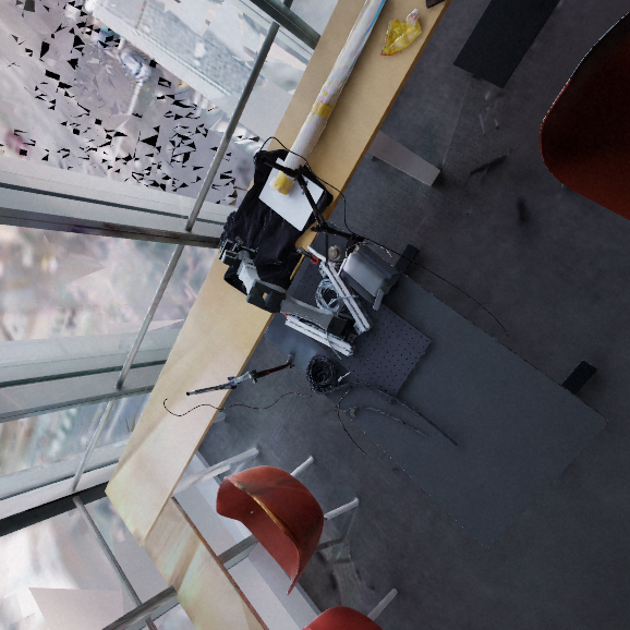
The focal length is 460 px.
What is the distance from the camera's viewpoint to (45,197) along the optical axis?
1756 millimetres

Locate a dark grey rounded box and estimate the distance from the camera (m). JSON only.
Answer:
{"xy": [377, 270], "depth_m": 1.684}

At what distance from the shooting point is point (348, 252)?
1846 mm

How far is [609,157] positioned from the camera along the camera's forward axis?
1.653 metres

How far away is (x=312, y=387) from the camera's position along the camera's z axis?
6.348 ft

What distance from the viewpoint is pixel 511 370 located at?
1.512 meters

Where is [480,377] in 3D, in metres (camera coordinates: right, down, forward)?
(0.563, 0.214, 1.570)

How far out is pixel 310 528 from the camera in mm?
2248

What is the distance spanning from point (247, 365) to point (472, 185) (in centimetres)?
185.1

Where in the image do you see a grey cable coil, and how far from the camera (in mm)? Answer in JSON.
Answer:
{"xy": [340, 300], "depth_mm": 1833}

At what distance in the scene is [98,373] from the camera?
101.92 inches

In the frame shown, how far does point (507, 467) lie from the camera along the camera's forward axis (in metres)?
1.528

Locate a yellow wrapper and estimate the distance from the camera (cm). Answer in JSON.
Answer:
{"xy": [399, 39], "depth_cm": 172.7}

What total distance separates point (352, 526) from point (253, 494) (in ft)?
2.984

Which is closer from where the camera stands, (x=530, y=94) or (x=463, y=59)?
(x=530, y=94)

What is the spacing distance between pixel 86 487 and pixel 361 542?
5.793 ft

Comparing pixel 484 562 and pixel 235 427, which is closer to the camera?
pixel 484 562

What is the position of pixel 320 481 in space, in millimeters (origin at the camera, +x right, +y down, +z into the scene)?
(38, 1057, 2926)

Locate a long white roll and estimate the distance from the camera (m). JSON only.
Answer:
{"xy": [366, 15], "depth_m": 1.770}

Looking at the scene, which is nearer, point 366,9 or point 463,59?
point 366,9

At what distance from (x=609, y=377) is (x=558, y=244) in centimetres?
63.5
